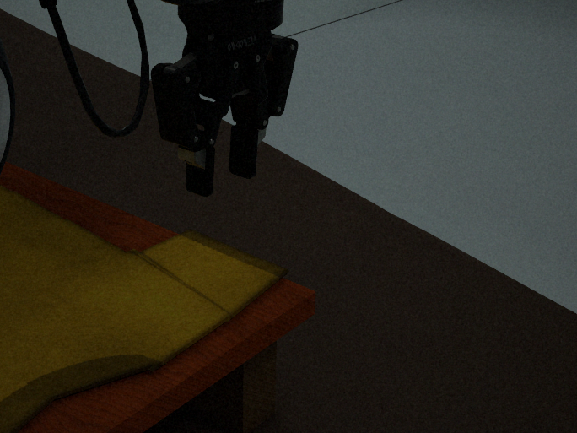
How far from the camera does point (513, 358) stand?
1.265 metres

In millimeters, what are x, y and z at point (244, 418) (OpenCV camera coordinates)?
(-33, 152, 1156)

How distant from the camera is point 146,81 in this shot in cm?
83.2

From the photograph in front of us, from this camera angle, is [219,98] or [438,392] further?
[438,392]

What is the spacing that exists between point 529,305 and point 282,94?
1.071 feet

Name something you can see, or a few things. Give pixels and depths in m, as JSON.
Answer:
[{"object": "orange wooden platform", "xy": [244, 374], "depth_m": 1.136}]

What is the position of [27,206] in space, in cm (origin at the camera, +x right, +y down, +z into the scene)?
(-21.1, -0.8, 123.8)

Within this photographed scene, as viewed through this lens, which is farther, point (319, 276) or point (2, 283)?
point (319, 276)

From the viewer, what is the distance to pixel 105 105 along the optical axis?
1.676 m

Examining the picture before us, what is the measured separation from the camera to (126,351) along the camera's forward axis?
105.8cm

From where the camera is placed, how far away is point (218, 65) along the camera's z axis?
107.7 cm

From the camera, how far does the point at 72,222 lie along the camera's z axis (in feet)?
3.989

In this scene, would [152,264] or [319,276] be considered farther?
[319,276]

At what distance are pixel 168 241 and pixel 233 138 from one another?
0.103m

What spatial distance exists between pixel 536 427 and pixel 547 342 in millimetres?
118

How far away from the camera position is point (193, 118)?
1066 mm

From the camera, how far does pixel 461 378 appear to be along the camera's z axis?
48.77 inches

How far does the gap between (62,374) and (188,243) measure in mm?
195
